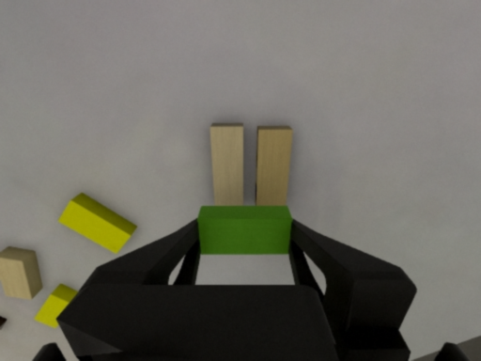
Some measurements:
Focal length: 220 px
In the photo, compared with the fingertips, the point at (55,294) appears lower.
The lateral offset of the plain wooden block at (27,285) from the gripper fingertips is 8.8 inches to the left.
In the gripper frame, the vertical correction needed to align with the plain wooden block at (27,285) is 4.2 inches down.
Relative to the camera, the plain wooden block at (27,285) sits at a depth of 9.0 inches.
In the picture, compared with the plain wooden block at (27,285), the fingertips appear higher.
